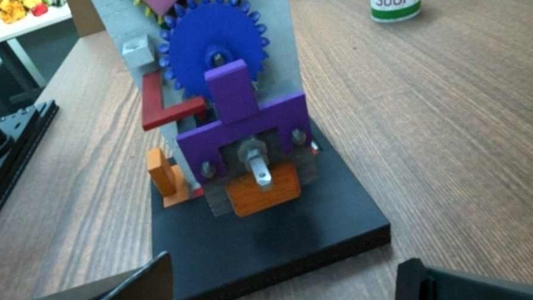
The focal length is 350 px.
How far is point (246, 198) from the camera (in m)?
0.21
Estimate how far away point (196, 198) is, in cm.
28.5
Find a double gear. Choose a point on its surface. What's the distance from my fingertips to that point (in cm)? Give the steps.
Where the fingertips would meet: pixel (285, 294), depth ≈ 6.9 cm
Double gear: pixel (205, 33), depth ≈ 18.8 cm
Ahead = object depth − fingertip depth = 18.8 − 6.9 = 11.9 cm
Right of the fingertips ≈ -3.0 cm
Down from the fingertips ≈ -10.1 cm
Straight-line distance = √(ahead² + right² + down²) = √(11.9² + (-3.0)² + (-10.1)²) = 15.9 cm
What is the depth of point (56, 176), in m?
0.41
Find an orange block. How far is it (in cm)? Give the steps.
Pixel: (162, 169)
Edges: (154, 148), (179, 203)
Size in the image = √((179 − 154)² + (203 − 148)²) = 60 px
Physical size ≈ 5.0 cm
Depth = focal length × physical size / size in the image = 350 × 5.0 / 60 = 29.2 cm
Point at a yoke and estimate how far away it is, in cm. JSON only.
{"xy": [237, 81], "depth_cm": 16.3}
